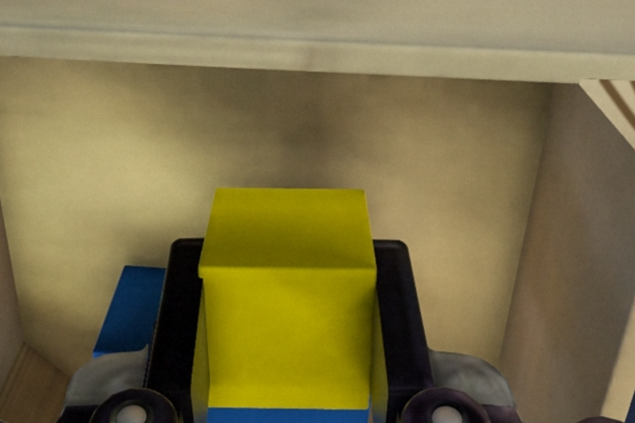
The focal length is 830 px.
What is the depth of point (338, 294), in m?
0.14
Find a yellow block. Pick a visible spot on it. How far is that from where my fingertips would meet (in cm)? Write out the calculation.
Where the fingertips would meet: pixel (286, 276), depth ~ 15.6 cm
Yellow block: pixel (311, 259), depth ~ 13.9 cm
Ahead = object depth - fingertip depth = 13.9 - 15.6 = -1.7 cm
Right of the fingertips ~ 0.4 cm
Down from the fingertips ~ -0.5 cm
Straight-line distance = sqrt(ahead**2 + right**2 + down**2) = sqrt((-1.7)**2 + 0.4**2 + (-0.5)**2) = 1.8 cm
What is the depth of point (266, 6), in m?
0.12
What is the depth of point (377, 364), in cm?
13.3
